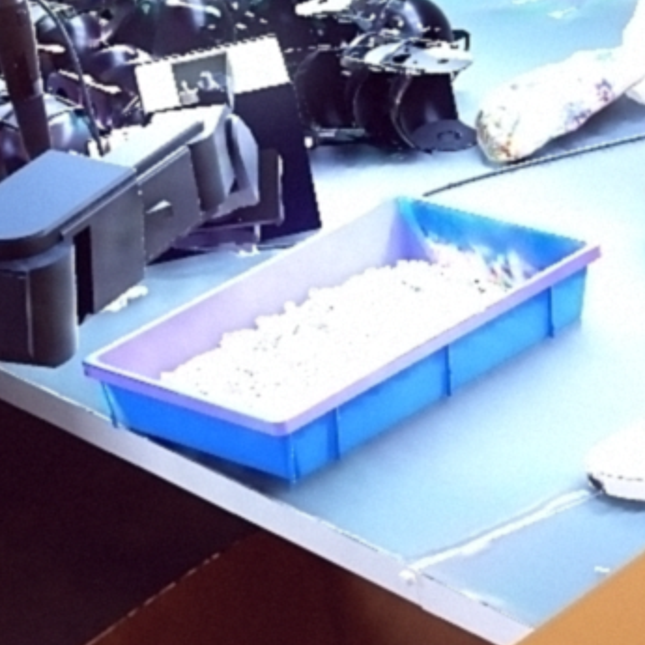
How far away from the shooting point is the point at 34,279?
339.6 cm

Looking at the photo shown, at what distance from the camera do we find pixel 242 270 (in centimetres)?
406.7

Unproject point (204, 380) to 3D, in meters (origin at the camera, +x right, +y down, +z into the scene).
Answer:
(-0.096, 0.047, 3.807)

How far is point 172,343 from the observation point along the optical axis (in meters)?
3.844

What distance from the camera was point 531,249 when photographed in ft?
12.721

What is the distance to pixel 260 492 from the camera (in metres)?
3.660

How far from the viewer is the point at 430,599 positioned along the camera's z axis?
11.444 feet

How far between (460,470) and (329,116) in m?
0.740

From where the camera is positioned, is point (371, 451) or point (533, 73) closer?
point (371, 451)

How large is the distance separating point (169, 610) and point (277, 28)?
0.781 metres

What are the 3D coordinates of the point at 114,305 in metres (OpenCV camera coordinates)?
(-0.179, -0.015, 4.040)

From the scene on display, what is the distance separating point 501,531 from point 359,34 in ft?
3.020

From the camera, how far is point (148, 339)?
12.563ft

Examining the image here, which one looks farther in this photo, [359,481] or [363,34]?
[363,34]

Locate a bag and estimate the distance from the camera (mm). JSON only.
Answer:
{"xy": [574, 100], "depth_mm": 4193}

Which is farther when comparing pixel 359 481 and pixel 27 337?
pixel 359 481

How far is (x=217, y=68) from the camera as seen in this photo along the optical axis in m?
4.176

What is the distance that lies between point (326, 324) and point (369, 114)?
48.1cm
